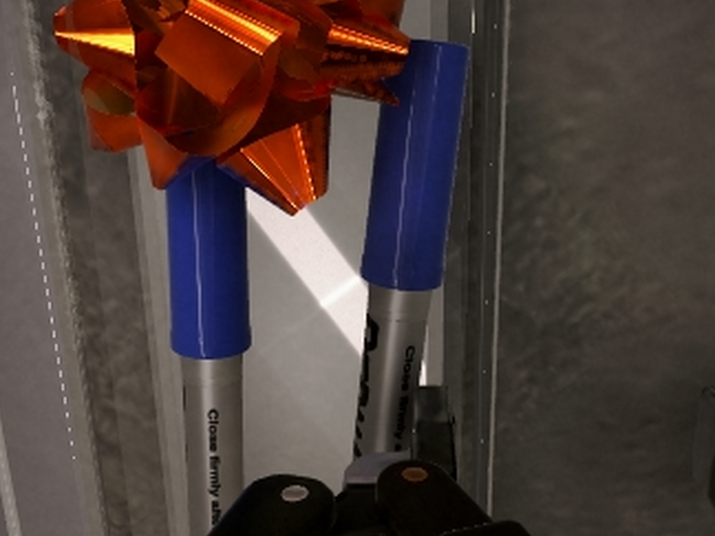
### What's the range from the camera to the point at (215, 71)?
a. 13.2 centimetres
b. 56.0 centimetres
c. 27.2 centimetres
a

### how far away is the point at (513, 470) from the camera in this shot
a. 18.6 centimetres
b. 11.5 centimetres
a

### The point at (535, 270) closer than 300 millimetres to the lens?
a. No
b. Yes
b

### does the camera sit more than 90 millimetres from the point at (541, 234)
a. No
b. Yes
b

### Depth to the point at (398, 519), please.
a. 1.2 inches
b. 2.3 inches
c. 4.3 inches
c

